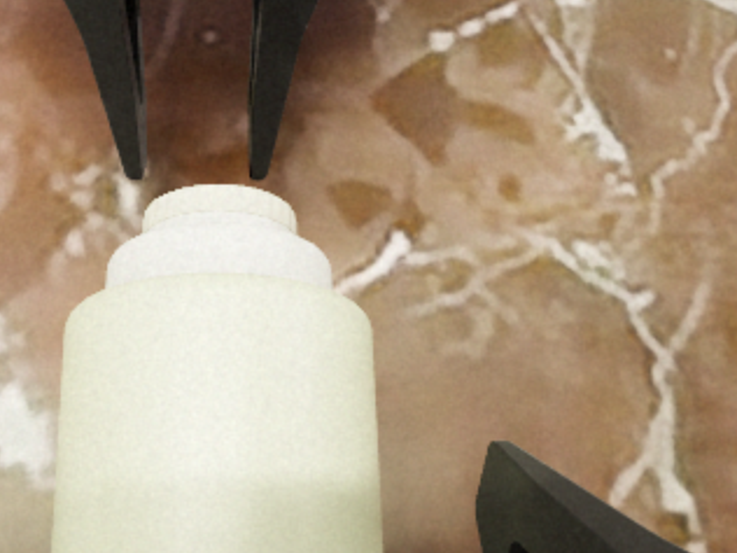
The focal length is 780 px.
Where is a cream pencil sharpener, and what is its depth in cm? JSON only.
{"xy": [255, 402], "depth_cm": 9.7}
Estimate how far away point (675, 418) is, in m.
0.18
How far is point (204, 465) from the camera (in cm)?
9.4
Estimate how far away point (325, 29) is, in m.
0.21
